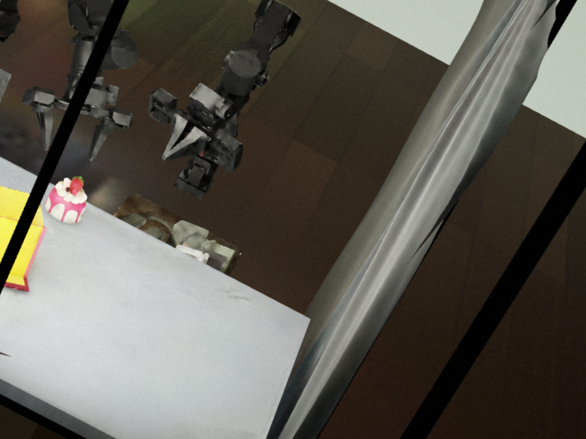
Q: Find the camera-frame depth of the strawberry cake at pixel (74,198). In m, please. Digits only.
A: 2.46
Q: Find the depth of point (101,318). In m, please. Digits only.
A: 2.28
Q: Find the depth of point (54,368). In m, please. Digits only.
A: 2.11
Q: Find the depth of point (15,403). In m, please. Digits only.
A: 2.09
